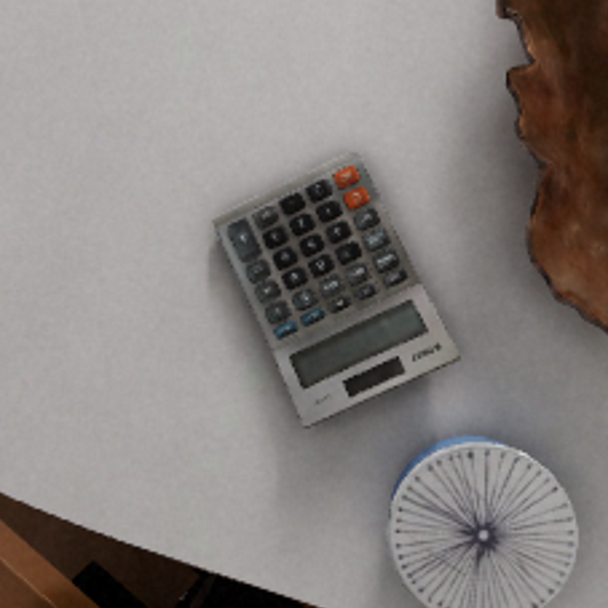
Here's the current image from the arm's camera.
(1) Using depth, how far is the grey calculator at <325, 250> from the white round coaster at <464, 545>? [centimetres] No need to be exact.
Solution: The real-world distance between the grey calculator at <325, 250> and the white round coaster at <464, 545> is approximately 18 centimetres.
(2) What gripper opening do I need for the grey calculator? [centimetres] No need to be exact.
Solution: The true width of the grey calculator is 10 centimetres.
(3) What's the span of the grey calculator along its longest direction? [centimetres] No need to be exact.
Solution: The longest measurement of the grey calculator is around 14 centimetres.
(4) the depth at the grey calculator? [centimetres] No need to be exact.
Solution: The camera is separated from the grey calculator by 31 centimetres.
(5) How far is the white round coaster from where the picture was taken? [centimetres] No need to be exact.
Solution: The z-distance from the camera to the white round coaster is 29 centimetres.
